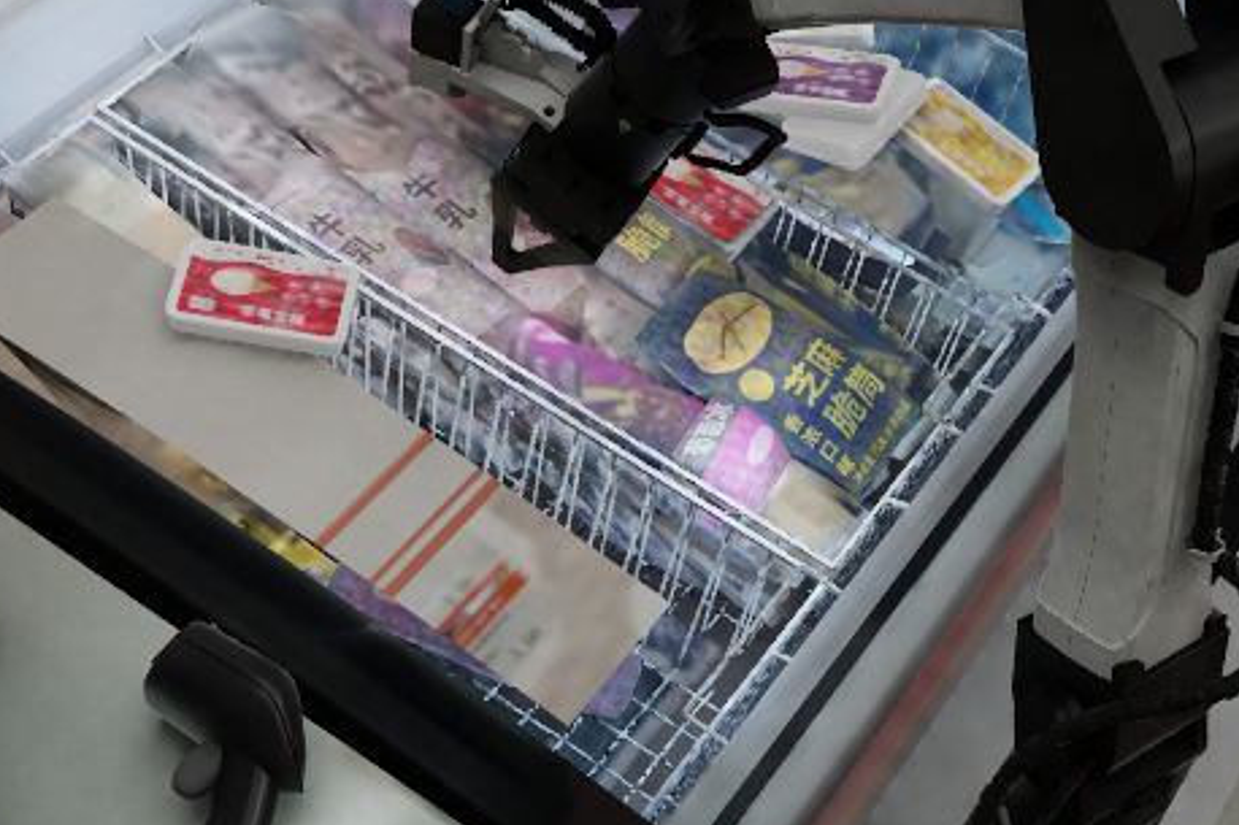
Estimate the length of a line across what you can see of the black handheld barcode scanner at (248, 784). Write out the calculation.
Physical size ≈ 5.6 cm
Edges: (176, 790), (305, 780)
Size in the image = √((305 − 176)² + (790 − 780)²) = 129 px
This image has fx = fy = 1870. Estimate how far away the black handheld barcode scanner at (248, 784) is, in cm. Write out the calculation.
Depth = focal length × physical size ÷ size in the image = 1870 × 5.6 ÷ 129 = 81.2 cm
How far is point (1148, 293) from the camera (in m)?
0.672
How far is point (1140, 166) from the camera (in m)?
0.633
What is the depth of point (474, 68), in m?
0.950
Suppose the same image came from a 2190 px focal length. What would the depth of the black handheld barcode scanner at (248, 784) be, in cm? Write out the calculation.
Depth = focal length × physical size ÷ size in the image = 2190 × 5.6 ÷ 129 = 95.1 cm
